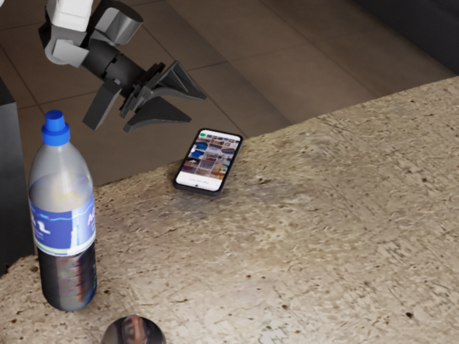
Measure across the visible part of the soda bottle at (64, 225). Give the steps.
Actual span ≈ 7.4 cm
Endpoints: (32, 228), (94, 224)
Span in pixels = √((94 - 32)² + (228 - 224)²) = 62 px
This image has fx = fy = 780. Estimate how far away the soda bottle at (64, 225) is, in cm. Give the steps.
Depth = focal length · actual span / span in pixels = 780 · 7.4 / 62 = 93.1 cm
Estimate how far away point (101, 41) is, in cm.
127.7
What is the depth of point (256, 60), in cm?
327.5
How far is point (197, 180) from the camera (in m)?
1.241
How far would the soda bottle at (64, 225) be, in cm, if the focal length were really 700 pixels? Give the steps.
Depth = focal length · actual span / span in pixels = 700 · 7.4 / 62 = 83.5 cm
